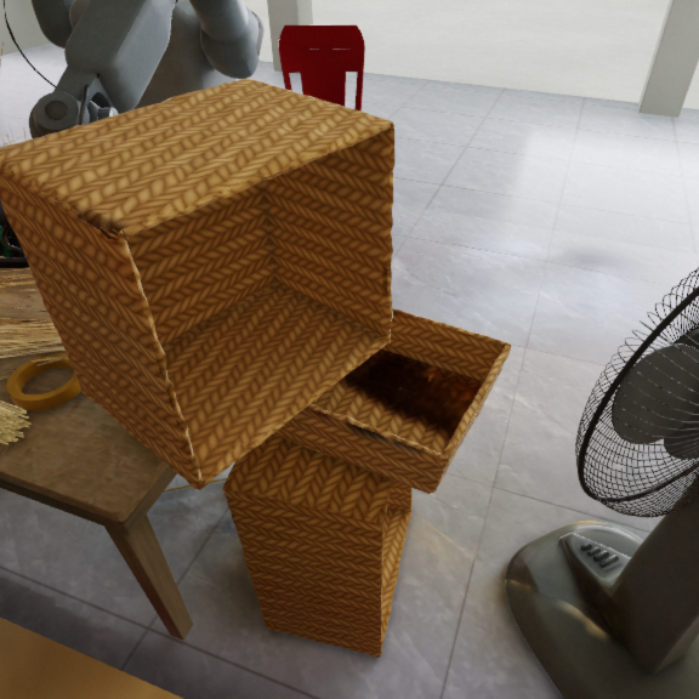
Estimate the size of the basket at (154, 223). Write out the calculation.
Real span ≈ 41.0 cm
Edges: (59, 335), (393, 190)
Span in the image = √((393 - 59)² + (335 - 190)²) = 364 px
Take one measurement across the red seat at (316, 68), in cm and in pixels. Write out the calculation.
Real span ≈ 30.7 cm
Edges: (281, 68), (363, 68)
Span in the image = 363 - 281 = 82 px
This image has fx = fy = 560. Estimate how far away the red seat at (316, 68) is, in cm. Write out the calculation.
Depth = focal length · real span / span in the image = 560 · 30.7 / 82 = 209.7 cm
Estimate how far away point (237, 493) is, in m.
0.732
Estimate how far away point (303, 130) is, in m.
0.576
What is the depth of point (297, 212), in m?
0.778
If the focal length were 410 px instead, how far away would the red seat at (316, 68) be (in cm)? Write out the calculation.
Depth = focal length · real span / span in the image = 410 · 30.7 / 82 = 153.5 cm
